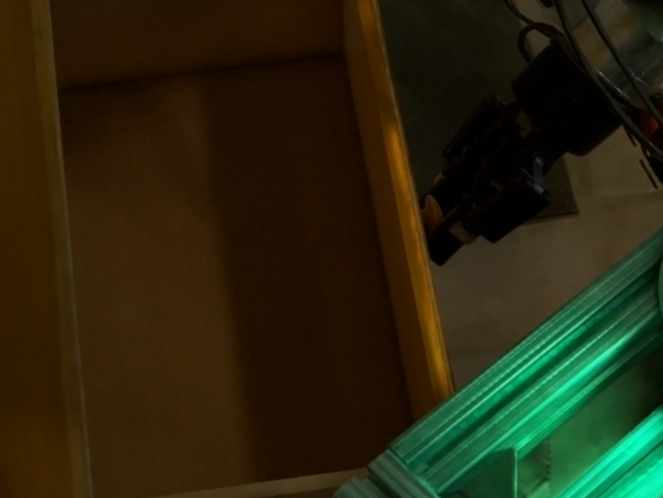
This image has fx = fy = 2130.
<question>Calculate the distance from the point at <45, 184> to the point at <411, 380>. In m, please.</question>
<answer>roughly 0.49 m</answer>
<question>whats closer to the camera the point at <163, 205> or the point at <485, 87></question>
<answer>I'd say the point at <163, 205>.</answer>
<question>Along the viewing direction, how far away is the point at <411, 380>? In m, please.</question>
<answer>1.51 m.</answer>
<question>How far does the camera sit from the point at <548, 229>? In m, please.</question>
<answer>Approximately 2.13 m.</answer>
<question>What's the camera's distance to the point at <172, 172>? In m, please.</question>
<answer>Around 1.67 m.</answer>
